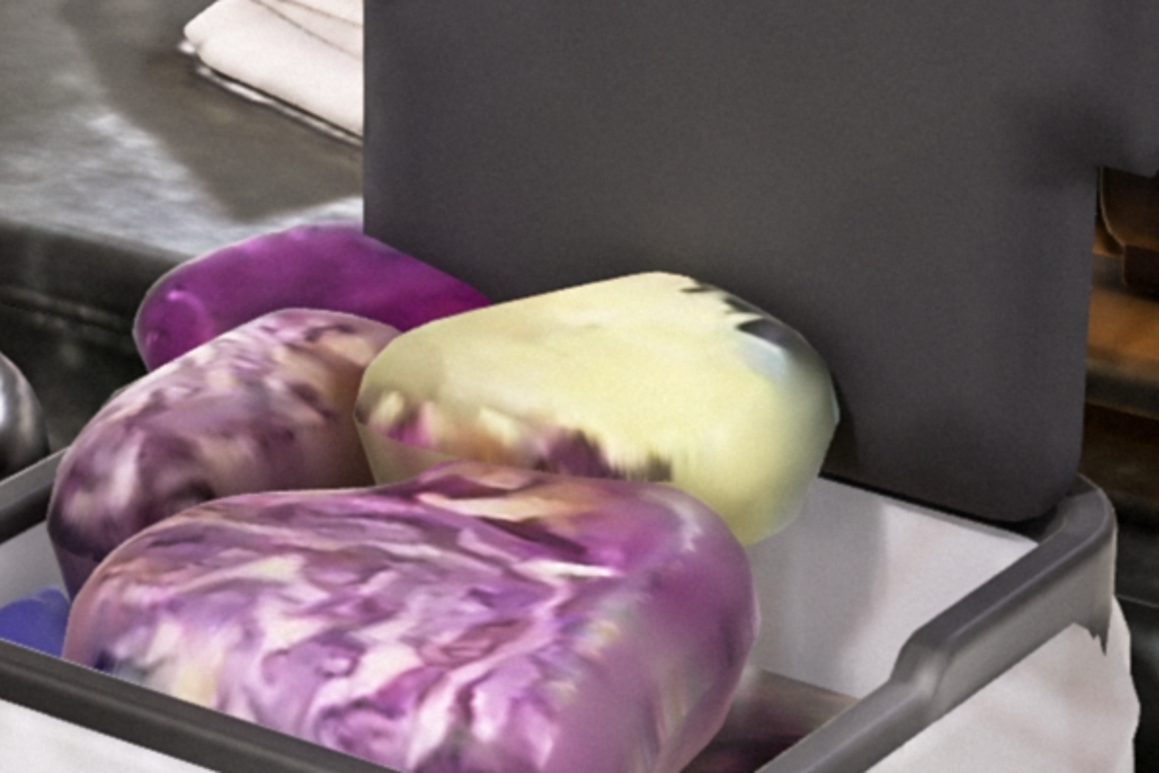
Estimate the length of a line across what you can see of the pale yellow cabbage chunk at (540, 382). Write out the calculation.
Physical span ≈ 8.5 cm
Edge pixels: (376, 355), (834, 431)
Apparent span = sqrt((834 - 376)^2 + (431 - 355)^2) = 464 px
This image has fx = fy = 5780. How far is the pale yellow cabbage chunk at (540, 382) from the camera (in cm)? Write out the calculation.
Distance from the camera = focal length * physical span / apparent span = 5780 * 8.5 / 464 = 105.9 cm
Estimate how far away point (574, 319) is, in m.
1.058
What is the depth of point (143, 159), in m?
1.230
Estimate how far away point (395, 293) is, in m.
1.105
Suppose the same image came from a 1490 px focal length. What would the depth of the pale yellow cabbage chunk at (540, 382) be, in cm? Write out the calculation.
Distance from the camera = focal length * physical span / apparent span = 1490 * 8.5 / 464 = 27.3 cm
